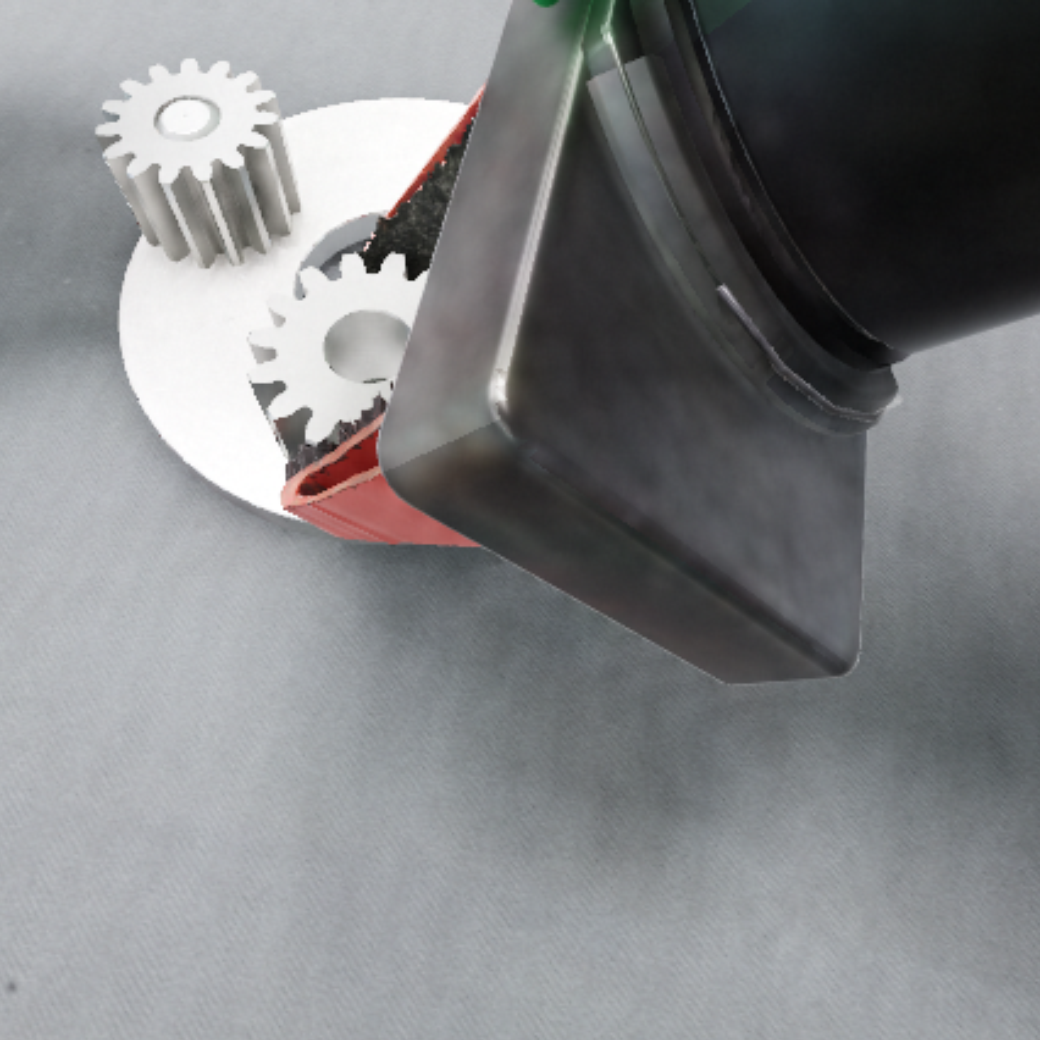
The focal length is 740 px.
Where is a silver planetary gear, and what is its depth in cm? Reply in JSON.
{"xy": [238, 169], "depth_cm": 16.7}
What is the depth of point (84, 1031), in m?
0.13
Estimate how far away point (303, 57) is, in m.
0.23
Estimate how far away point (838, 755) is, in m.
0.15
